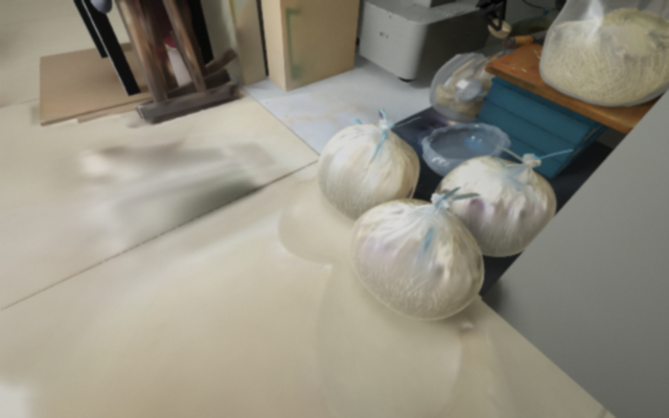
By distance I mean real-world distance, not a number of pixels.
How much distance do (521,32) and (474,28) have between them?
0.412 m

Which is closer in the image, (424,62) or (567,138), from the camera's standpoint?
(567,138)

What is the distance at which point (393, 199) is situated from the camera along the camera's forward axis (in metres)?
0.689

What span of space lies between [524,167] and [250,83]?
0.974 metres

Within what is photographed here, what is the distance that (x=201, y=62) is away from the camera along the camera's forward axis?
103.7cm

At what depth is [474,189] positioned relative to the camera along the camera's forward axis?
63.5cm

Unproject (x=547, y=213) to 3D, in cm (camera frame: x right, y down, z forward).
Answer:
(41.8, 0.9, 61.9)

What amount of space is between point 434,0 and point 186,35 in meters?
0.852

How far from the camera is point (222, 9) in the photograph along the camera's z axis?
40.55 inches

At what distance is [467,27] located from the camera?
45.93 inches

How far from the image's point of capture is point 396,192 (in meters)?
0.686

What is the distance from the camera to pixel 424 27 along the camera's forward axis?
1.029 metres

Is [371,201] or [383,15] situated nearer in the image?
[371,201]

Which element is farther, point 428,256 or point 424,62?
point 424,62

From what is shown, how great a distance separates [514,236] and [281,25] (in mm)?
906

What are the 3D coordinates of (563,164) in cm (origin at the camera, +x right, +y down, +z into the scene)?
(62.9, -12.2, 86.2)

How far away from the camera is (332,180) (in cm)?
69.2
